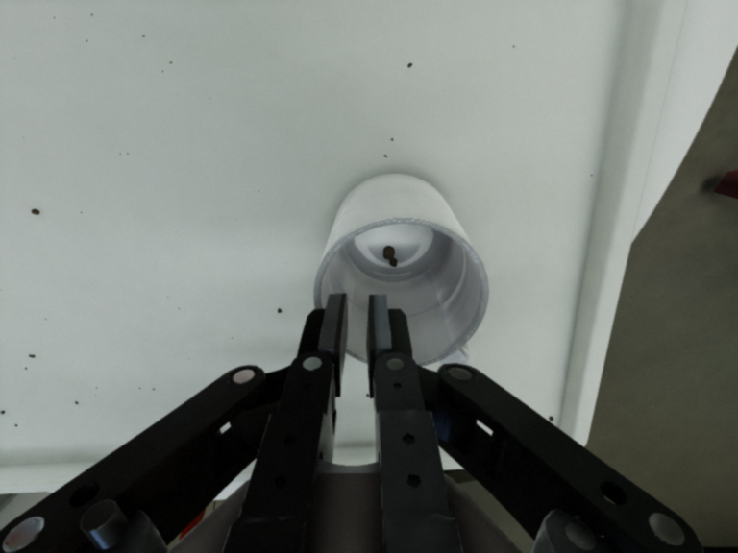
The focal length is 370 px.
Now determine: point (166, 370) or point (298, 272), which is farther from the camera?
Point (166, 370)
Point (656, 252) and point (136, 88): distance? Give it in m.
1.233 metres
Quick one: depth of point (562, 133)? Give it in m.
0.226 metres
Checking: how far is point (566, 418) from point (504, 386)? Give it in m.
0.060 metres
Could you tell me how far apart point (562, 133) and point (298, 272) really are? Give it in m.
0.196 metres
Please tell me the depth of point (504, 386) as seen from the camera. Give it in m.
0.316 metres
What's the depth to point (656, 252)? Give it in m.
1.021 metres
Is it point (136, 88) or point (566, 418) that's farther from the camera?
Point (566, 418)
